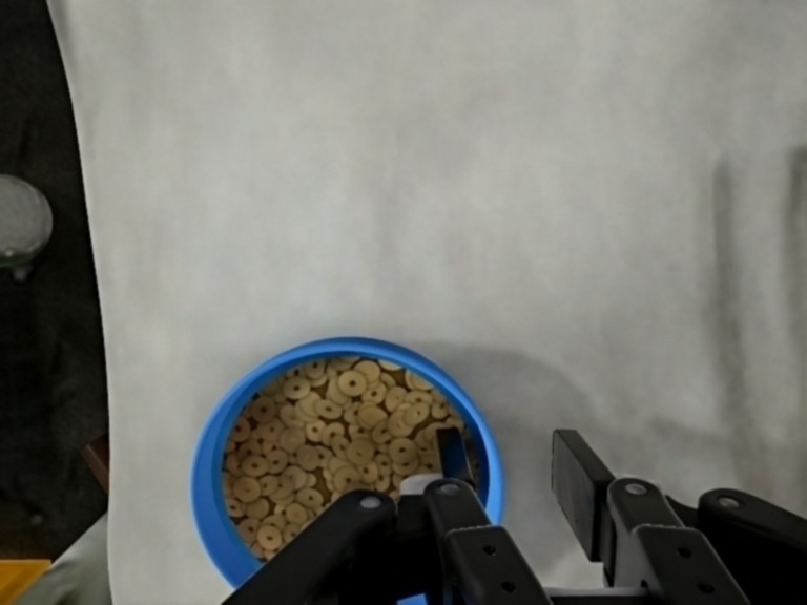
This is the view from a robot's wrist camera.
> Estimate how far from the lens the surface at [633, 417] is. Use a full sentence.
Along the camera's viewing axis, the surface at [633, 417] is 0.200 m out.
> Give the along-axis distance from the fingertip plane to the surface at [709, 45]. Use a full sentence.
The surface at [709, 45] lies ahead of the gripper tips, along the gripper axis, by 0.032 m.
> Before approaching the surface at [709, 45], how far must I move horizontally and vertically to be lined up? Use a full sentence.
Lining up the fingers on the surface at [709, 45] means moving them 0.071 m to the right and 0.133 m up.
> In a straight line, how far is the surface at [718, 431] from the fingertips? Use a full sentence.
The separation between the fingertips and the surface at [718, 431] measures 0.091 m.
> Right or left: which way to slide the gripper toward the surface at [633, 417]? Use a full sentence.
The surface at [633, 417] is positioned to the gripper's right.
